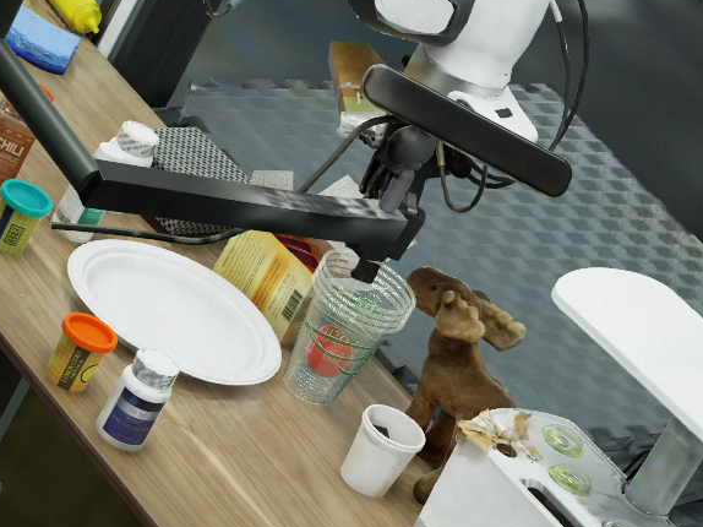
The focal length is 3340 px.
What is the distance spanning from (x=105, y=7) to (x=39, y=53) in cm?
16.1

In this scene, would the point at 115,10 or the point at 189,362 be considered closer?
the point at 189,362

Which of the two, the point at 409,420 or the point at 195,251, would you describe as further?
the point at 195,251

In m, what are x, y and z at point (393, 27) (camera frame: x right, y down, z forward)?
(0.036, -0.202, 2.866)

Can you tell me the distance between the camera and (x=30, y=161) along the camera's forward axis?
3266 mm

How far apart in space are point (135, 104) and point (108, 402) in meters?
0.66

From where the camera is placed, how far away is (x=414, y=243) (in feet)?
10.61

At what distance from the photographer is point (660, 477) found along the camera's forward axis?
114.91 inches

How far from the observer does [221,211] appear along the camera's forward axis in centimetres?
237.9

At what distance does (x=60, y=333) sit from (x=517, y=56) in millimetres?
484

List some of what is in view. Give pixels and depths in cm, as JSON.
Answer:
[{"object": "orange lid tub", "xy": [66, 365], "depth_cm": 291.9}, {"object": "white plate", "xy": [154, 291], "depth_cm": 316.0}, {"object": "white bottle", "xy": [140, 407], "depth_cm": 286.9}, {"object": "clear cup", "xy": [336, 356], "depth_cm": 308.6}]

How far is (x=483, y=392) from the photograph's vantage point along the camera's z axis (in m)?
3.04

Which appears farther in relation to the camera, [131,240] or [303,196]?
[131,240]

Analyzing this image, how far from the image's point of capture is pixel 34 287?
10.040 feet

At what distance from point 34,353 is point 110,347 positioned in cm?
8.5

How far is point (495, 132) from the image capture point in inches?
97.40

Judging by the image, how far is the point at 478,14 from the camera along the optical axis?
2.88 m

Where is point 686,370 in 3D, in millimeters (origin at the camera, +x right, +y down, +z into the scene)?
(281, 90, 2808)
